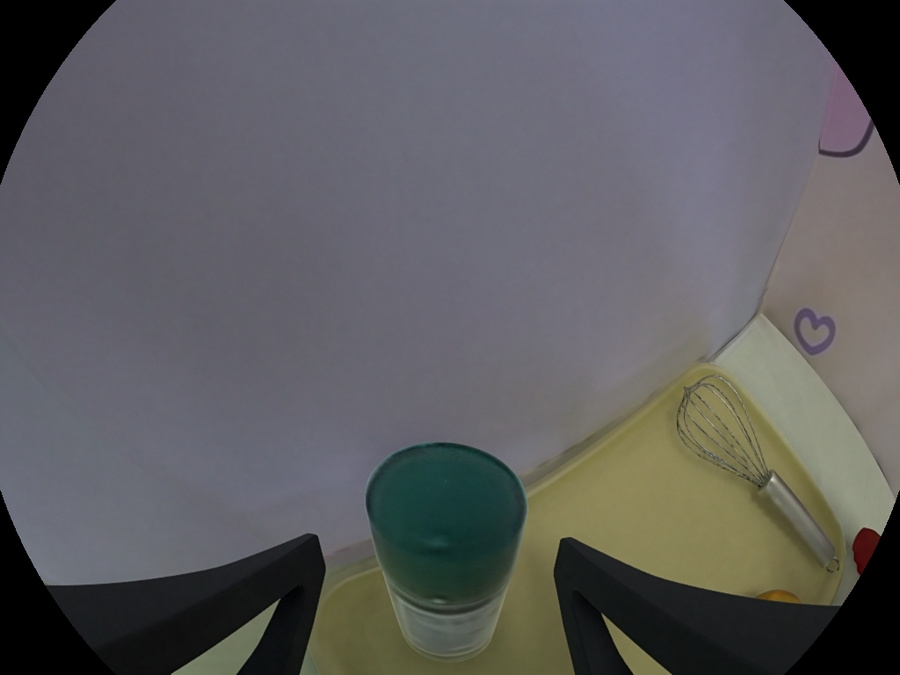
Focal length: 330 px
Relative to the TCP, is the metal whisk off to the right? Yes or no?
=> Yes.
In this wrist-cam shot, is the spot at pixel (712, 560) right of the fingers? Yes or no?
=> Yes.
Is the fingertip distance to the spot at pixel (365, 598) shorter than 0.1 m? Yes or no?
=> Yes.
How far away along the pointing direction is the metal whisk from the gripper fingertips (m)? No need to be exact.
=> 0.03
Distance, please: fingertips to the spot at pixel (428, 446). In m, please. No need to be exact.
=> 0.03
